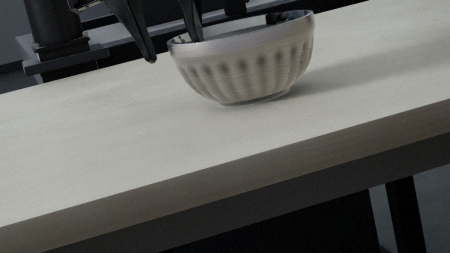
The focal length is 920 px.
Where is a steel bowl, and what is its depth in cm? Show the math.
Location: (250, 48)
Edge pixels: (181, 75), (312, 47)
Apparent size = √((312 - 181)² + (75 - 47)²) = 134 px
Physical size ≈ 12.0 cm
Depth = focal length × physical size / apparent size = 920 × 12.0 / 134 = 82.4 cm
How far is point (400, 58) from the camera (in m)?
0.885
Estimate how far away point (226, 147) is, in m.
0.690
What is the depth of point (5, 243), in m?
0.616
